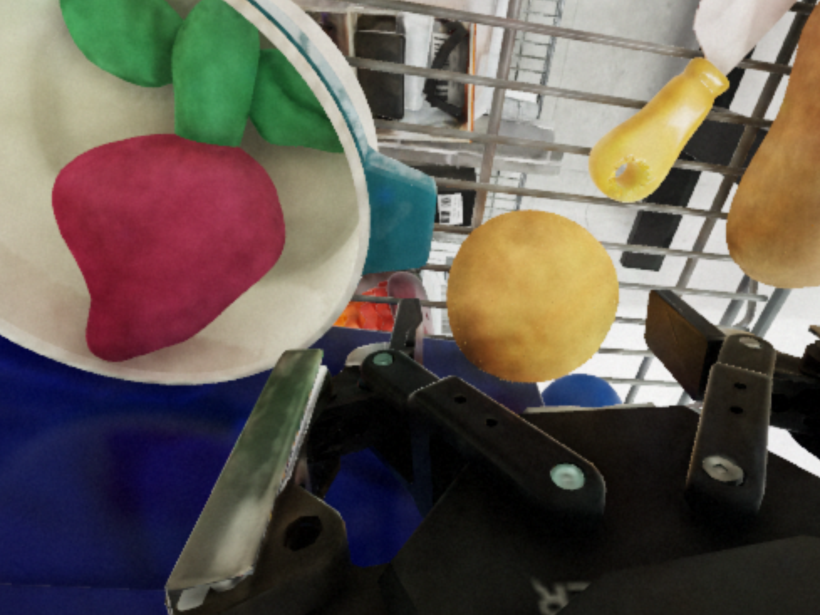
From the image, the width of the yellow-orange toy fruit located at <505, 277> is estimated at 59 millimeters.
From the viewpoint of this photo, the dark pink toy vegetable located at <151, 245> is 128 millimeters away.
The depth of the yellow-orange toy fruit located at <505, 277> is 145 millimeters.
